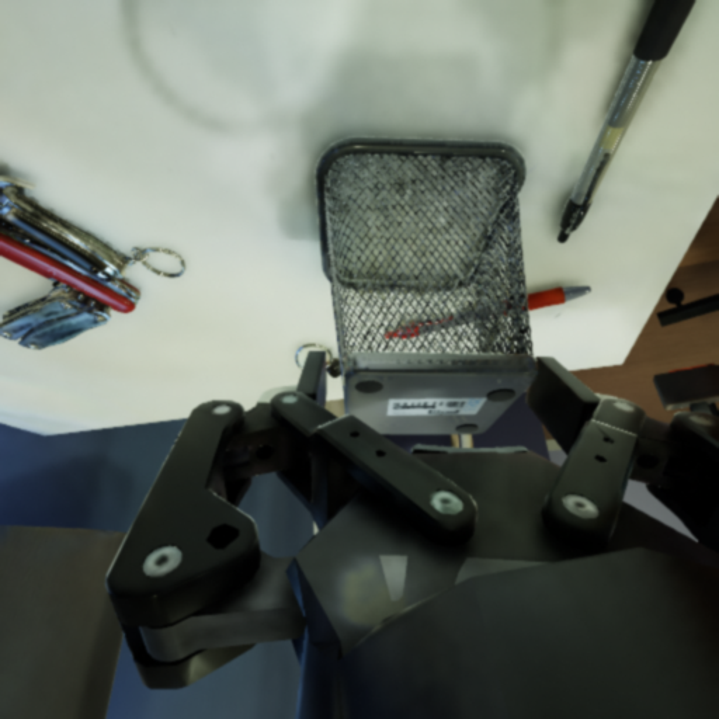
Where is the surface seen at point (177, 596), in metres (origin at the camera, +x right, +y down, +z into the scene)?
(-0.029, 0.038, 0.061)

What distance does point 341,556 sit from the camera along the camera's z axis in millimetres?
67

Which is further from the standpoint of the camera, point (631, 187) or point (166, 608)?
point (631, 187)

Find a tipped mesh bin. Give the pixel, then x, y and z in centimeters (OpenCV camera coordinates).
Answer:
(412, 398), at (2.0, 1.5, 14.6)

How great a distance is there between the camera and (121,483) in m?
0.672

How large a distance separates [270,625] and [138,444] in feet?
2.530

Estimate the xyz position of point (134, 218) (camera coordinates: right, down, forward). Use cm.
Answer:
(-12.4, -7.7, 20.9)

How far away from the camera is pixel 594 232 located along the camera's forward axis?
214 millimetres

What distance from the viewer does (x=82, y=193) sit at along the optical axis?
19.5 cm

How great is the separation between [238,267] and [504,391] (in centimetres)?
18.1

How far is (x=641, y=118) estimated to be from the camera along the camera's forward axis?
0.160 m

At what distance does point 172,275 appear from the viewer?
0.245 meters

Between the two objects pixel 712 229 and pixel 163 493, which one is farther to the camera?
pixel 712 229

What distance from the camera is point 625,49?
0.139m

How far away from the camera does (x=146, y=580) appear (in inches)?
2.37

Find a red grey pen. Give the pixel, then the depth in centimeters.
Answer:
[532, 301], 25.5 centimeters

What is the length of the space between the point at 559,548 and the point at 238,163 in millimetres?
193

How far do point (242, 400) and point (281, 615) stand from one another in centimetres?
39.0

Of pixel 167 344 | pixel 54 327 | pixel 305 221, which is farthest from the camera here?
pixel 167 344
